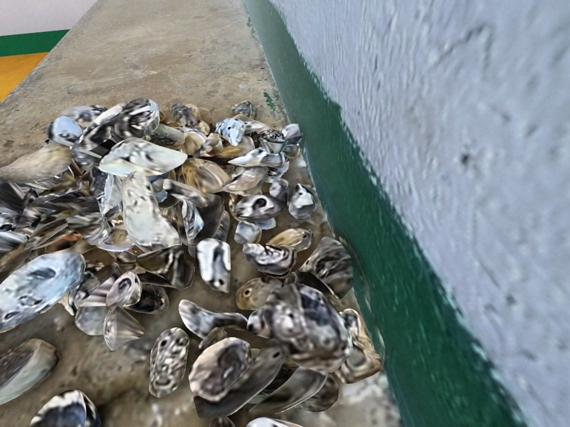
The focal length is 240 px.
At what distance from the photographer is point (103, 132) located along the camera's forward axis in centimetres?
22.6

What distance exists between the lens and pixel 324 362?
15.2cm

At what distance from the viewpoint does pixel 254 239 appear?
23.2 centimetres

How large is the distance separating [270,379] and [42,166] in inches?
10.68

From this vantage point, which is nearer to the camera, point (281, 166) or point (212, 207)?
point (212, 207)

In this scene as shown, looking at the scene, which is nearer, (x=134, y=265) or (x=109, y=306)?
(x=109, y=306)

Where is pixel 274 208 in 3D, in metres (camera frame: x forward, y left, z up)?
(0.247, 0.011, 0.006)

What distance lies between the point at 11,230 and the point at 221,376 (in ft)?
0.78

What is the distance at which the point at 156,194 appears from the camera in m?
0.26

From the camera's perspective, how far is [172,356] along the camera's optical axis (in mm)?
179

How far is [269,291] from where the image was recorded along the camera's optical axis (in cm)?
19.9

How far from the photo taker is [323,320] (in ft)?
0.53

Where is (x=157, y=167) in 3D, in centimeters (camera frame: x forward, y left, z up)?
(21.3, 11.5, 4.2)

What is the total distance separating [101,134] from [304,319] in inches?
9.72

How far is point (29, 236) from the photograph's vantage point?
0.23m

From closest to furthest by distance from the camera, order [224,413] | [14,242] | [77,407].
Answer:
[224,413], [77,407], [14,242]

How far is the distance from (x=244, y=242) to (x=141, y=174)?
10.7 cm
